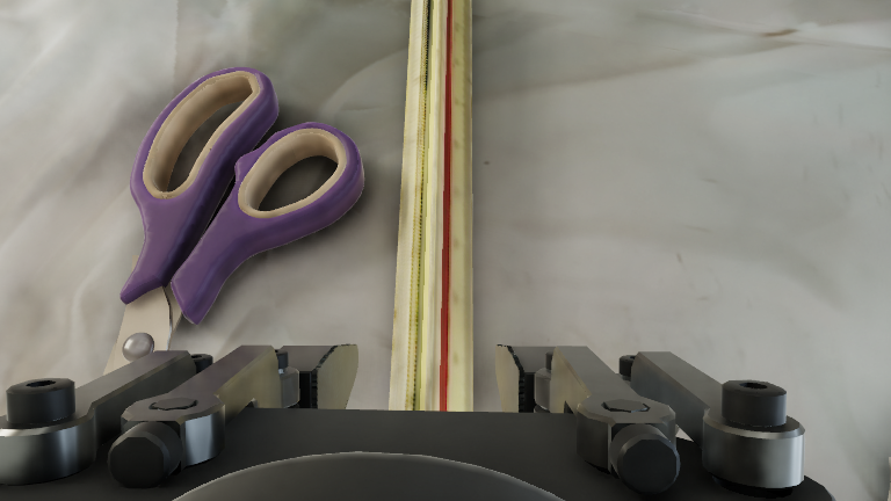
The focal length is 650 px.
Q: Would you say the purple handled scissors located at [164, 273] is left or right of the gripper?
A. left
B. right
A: A. left
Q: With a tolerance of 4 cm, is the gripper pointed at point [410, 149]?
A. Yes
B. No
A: B. No
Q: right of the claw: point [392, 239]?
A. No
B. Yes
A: A. No
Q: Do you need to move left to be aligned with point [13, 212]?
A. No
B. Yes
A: B. Yes
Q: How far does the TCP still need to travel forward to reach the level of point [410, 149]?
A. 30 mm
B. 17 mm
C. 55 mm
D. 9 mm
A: C. 55 mm
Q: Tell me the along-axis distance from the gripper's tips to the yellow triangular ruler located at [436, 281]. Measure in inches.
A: 0.5 in
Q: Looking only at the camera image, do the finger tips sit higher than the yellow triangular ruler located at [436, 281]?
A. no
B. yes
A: A. no
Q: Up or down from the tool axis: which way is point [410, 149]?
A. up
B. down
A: A. up
